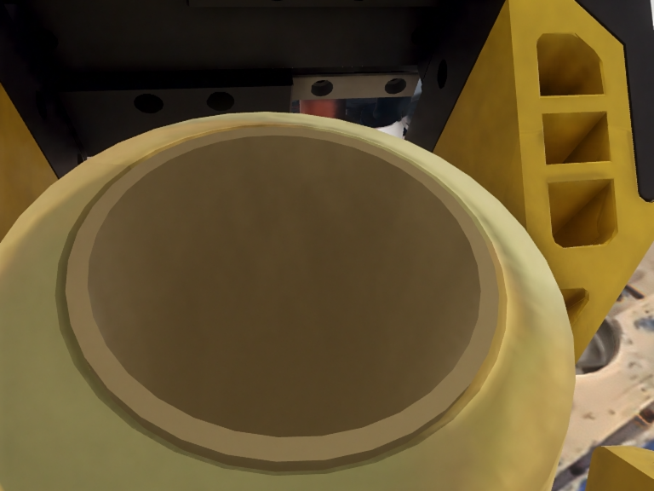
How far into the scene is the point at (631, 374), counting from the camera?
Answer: The point at (631, 374) sits about 38.2 centimeters away.
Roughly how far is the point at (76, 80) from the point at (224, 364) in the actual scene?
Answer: I get 6.9 centimeters.
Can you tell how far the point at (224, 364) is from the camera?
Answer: Approximately 10.9 centimeters.
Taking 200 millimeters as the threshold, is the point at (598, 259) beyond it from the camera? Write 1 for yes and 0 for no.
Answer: 0
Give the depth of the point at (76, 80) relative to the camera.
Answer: I'd say 11.4 centimeters.
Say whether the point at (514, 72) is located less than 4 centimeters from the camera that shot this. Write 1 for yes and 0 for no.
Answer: 0
